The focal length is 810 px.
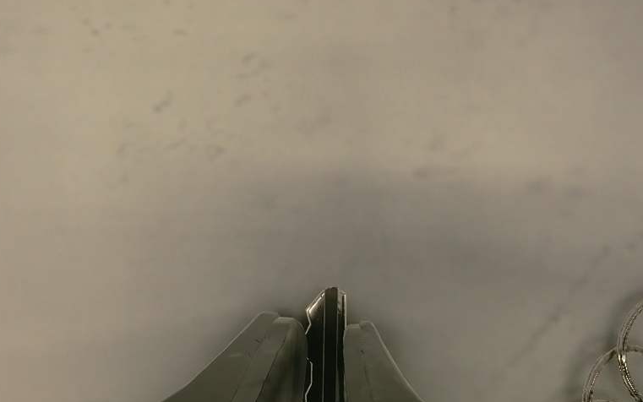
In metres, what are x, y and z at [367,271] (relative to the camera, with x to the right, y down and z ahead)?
(0.009, 0.013, 0.154)

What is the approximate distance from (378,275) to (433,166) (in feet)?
0.08

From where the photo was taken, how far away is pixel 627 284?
0.15m

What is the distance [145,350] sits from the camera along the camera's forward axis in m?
0.15

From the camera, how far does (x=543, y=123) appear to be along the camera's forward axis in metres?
0.15

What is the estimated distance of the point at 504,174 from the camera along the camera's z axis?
15.4cm

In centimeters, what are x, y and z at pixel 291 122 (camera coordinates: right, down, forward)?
(-0.6, -1.5, 15.5)

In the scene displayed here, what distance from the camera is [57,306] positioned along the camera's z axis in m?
0.16

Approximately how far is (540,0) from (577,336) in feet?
0.21

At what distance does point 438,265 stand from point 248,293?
0.119ft

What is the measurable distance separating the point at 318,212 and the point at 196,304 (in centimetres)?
2.9

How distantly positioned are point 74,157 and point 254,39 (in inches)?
1.60

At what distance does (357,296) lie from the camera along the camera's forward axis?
0.506 feet

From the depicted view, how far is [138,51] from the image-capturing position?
0.510 feet

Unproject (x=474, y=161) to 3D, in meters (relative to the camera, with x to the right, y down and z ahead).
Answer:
(0.029, -0.007, 0.154)

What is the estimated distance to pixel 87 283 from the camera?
0.16 meters

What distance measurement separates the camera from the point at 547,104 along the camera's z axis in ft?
0.50

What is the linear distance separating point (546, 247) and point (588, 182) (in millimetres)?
15
